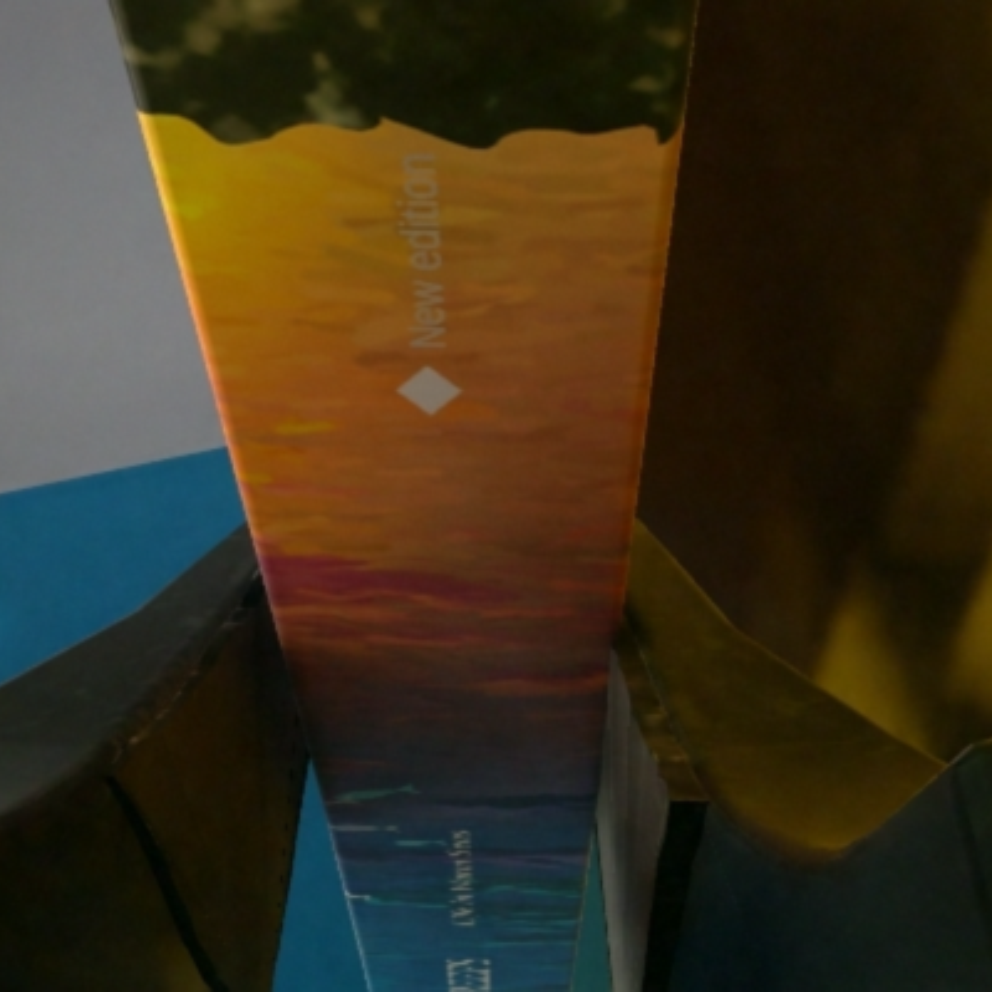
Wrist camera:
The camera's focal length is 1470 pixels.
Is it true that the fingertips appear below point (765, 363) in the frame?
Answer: yes
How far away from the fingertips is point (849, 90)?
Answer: 5.4 cm
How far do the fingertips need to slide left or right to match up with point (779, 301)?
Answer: right by 3.3 cm
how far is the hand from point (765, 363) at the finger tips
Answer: 3.7 cm
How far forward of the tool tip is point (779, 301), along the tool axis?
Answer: 1.6 cm
